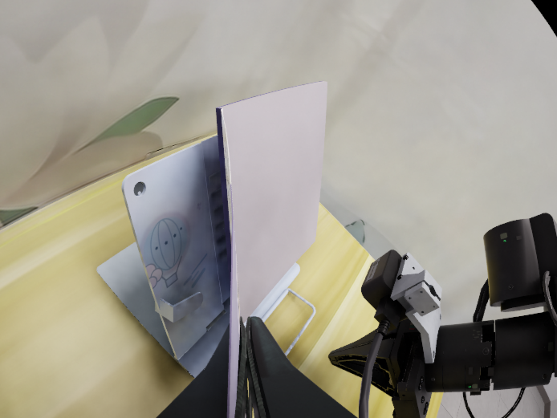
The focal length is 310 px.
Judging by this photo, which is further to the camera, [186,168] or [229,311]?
[229,311]

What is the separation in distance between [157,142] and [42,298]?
0.810 ft

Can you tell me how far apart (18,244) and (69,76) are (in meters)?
0.18

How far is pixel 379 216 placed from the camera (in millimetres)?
563

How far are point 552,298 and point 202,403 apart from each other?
247 millimetres

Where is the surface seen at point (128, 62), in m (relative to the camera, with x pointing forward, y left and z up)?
(0.237, 0.133, 0.137)

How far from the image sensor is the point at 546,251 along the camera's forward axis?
16.7 centimetres

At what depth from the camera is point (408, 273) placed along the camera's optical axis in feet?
0.68

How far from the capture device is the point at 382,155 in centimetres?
49.8

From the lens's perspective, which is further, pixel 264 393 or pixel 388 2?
pixel 388 2

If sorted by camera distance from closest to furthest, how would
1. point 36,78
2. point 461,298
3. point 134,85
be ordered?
point 36,78
point 134,85
point 461,298

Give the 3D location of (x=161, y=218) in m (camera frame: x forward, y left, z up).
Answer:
(0.200, 0.080, -0.006)

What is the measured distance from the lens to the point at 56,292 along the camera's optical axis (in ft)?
0.77

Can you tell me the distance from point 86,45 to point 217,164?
0.490ft

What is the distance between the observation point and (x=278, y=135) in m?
0.27

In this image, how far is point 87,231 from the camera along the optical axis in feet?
0.95

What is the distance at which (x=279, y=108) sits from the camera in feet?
0.85
